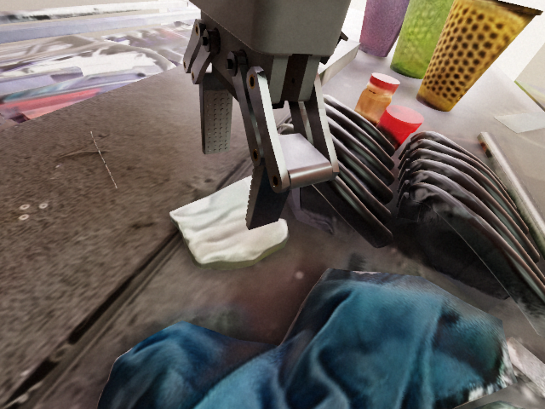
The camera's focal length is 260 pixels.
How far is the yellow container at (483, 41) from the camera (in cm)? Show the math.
Physical size ≈ 12.7 cm
Edge pixels: (445, 22), (490, 65)
Size in the image = √((490 − 445)² + (65 − 22)²) = 62 px
Depth = focal length × physical size / size in the image = 260 × 12.7 / 62 = 53.3 cm
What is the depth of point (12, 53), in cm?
116.0
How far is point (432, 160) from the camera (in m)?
0.282
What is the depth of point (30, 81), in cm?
84.1
